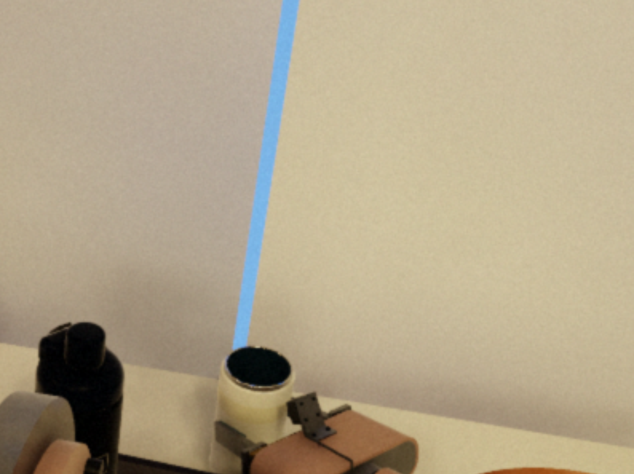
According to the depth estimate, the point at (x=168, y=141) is 1.27m from the camera.
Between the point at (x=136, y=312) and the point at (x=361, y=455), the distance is 0.46m.
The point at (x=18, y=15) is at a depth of 1.20m.
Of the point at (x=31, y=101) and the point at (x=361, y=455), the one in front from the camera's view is the point at (x=361, y=455).
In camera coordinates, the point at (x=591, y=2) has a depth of 1.16m.
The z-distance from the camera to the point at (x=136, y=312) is 1.38m.
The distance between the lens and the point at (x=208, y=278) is 1.35m.
